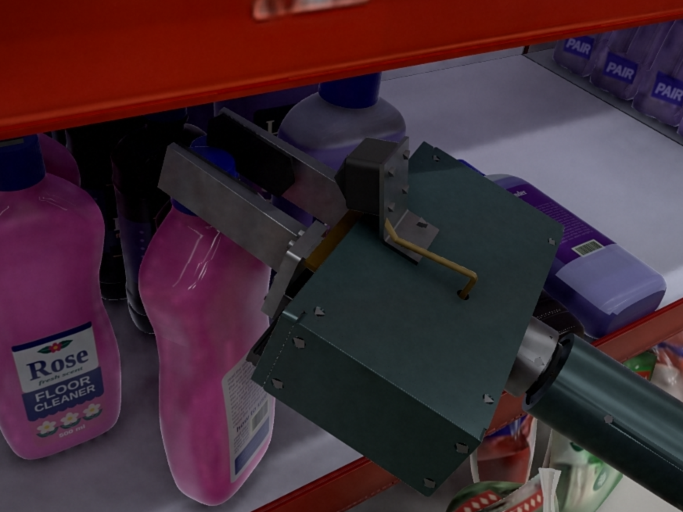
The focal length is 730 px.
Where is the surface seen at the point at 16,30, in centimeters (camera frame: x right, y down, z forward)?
(-8.7, -6.1, 20.0)

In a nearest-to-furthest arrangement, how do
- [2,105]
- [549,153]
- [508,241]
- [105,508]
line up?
1. [2,105]
2. [508,241]
3. [105,508]
4. [549,153]

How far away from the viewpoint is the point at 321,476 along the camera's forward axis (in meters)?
0.48

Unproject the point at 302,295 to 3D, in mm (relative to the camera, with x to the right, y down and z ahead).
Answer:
(-14, 14, 265)

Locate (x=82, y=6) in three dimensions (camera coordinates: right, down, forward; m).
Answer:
(-0.072, -0.069, 0.207)

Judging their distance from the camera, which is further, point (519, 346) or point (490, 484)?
point (490, 484)

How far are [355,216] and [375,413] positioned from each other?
0.09m

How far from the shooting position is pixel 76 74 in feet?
0.71

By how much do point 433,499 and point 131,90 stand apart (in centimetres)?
73.4

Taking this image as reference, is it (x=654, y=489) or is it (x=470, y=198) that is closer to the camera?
(x=654, y=489)

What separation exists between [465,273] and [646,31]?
32.50 inches

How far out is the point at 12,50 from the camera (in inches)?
7.98

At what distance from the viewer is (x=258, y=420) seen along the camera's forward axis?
1.429ft

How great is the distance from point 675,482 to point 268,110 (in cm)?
35.1

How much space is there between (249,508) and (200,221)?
0.21 metres

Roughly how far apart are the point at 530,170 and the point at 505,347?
58.8cm

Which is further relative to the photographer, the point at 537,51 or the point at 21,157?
the point at 537,51

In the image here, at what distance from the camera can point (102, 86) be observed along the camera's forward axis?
0.22 m

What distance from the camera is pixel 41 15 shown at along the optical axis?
0.20m

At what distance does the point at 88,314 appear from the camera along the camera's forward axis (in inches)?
16.66

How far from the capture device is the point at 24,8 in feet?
0.65

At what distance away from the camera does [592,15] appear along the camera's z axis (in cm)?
33.7

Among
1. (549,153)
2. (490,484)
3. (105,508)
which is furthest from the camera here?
(549,153)
